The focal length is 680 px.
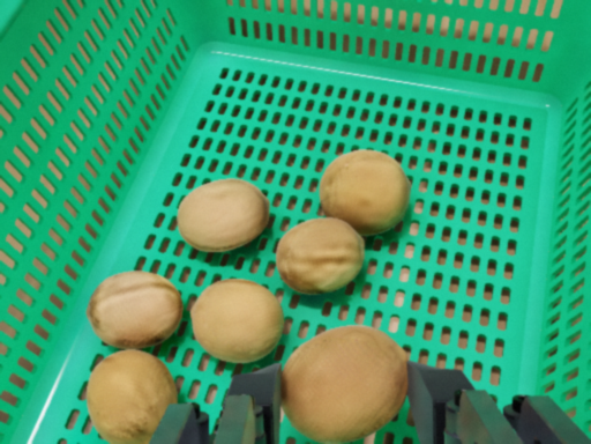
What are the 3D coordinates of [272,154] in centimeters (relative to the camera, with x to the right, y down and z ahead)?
(-1.1, -3.2, 32.9)

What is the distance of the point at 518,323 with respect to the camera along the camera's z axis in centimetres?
27.8

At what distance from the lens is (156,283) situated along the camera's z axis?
266 mm

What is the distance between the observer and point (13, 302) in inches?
9.98

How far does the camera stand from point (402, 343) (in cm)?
27.6

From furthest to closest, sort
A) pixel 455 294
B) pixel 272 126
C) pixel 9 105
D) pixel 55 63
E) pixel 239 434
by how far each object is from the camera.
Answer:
pixel 272 126
pixel 455 294
pixel 55 63
pixel 9 105
pixel 239 434

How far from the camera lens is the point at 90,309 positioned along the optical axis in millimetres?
265

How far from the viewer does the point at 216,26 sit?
1.177 feet

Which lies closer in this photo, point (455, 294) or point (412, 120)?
point (455, 294)

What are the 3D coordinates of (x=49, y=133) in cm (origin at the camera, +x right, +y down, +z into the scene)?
(-9.5, -3.4, 26.3)

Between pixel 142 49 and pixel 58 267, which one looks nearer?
pixel 58 267

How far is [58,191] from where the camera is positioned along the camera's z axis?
27.1 cm

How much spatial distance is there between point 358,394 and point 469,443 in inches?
2.47

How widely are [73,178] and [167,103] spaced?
0.260ft

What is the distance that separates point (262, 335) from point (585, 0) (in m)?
0.201

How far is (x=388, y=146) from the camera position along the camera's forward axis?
0.329 metres

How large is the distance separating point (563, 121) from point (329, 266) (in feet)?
0.463
